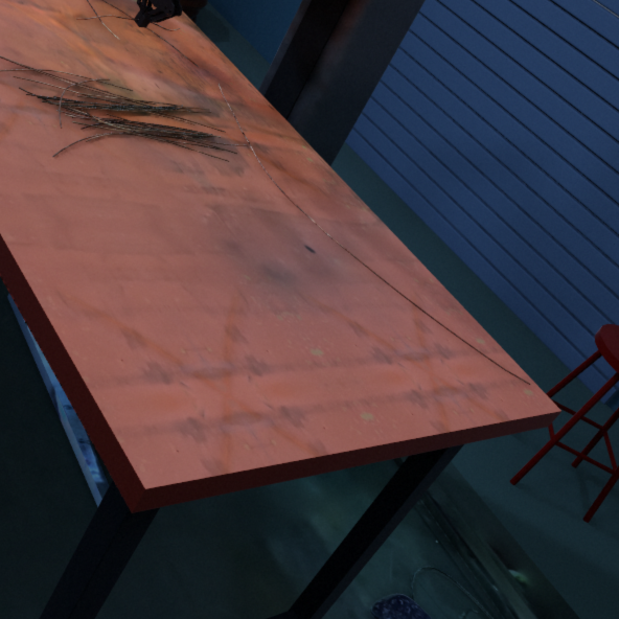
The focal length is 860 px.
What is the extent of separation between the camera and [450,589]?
1.96m

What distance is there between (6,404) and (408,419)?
1.06 meters

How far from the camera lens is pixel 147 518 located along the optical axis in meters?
0.86

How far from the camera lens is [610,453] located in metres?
2.48

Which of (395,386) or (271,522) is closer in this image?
(395,386)

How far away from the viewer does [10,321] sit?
1.95 meters

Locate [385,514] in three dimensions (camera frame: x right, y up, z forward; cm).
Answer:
(11.3, -30.6, 127.8)

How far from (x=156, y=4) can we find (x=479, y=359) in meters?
0.77

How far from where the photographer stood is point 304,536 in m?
1.86

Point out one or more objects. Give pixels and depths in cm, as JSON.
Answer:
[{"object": "dark blue rag", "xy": [391, 610], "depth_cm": 179.5}]

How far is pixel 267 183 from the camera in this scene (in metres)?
1.32

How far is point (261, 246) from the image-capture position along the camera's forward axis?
1.15 meters

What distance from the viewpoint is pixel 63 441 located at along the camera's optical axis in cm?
174.5

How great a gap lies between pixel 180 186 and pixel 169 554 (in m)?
0.80

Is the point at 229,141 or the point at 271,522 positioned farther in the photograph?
the point at 271,522

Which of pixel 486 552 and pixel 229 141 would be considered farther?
pixel 486 552

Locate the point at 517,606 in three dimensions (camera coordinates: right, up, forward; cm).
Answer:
(48.0, -68.9, 198.6)

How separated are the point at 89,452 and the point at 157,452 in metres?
1.03
